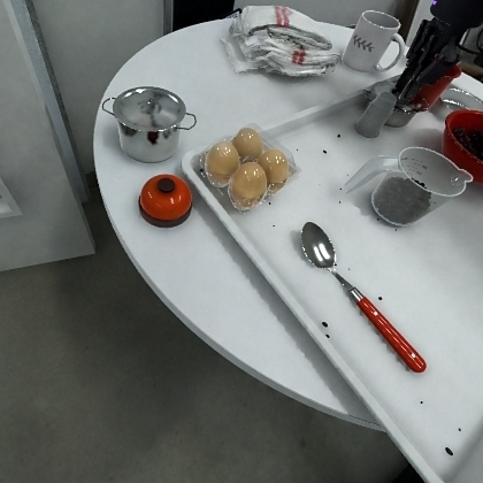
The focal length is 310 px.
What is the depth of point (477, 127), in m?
0.549
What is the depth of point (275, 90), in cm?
61.2
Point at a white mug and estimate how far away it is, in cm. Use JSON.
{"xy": [363, 53], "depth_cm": 66.4}
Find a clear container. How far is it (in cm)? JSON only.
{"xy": [408, 183], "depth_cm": 37.6}
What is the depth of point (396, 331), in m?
0.333
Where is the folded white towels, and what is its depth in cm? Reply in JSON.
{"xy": [289, 61], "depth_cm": 60.8}
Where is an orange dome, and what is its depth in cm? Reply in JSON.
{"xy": [167, 205], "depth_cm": 37.2}
